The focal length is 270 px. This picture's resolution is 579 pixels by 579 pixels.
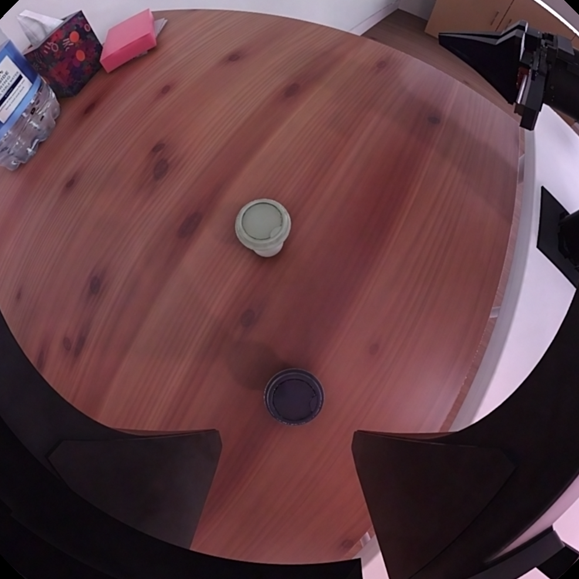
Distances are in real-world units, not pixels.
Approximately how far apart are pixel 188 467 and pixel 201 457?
12mm

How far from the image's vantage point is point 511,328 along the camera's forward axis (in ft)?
0.587

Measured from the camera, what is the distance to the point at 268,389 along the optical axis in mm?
153

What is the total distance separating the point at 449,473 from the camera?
37mm

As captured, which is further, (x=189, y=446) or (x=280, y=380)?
(x=280, y=380)

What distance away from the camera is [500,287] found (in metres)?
0.948

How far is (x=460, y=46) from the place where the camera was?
128mm

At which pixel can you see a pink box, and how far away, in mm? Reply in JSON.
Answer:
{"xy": [138, 26], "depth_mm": 238}

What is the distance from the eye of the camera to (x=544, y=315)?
18.0cm

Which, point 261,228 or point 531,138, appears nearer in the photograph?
point 261,228

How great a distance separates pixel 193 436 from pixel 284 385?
80mm

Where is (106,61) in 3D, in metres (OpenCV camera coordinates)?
(-0.270, -0.333, 0.234)

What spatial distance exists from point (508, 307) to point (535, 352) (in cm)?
5.3

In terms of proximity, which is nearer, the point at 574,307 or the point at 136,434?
the point at 574,307

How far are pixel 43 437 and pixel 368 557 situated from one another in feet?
0.904

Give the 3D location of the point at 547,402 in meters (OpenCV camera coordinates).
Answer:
(0.032, 0.014, 0.021)

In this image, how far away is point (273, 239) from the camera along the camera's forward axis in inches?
6.46

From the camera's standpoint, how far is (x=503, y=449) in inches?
1.03
